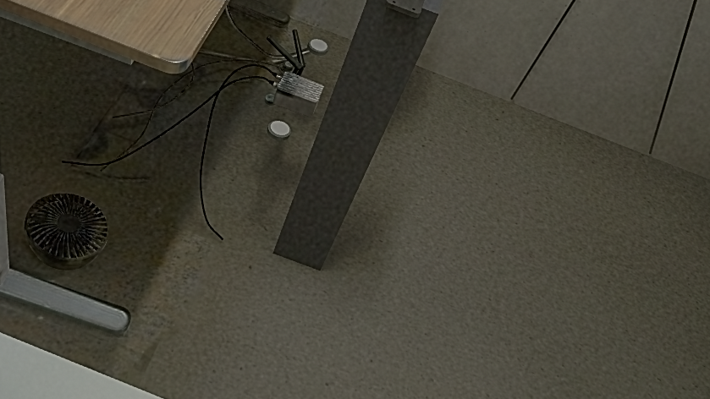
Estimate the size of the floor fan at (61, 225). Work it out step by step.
Physical span: about 20.9 cm
Edge pixels: (36, 201), (94, 258)
Span in the image = sqrt((94 - 36)^2 + (258 - 201)^2) = 81 px
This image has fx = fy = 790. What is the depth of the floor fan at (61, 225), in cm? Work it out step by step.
Distance from the camera = focal length * physical span / span in the image = 790 * 20.9 / 81 = 203.8 cm
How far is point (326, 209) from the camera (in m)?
2.013
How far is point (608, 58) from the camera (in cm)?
264.7
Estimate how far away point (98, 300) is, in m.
1.943
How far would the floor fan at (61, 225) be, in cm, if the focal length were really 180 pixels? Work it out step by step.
Distance from the camera = focal length * physical span / span in the image = 180 * 20.9 / 81 = 46.4 cm
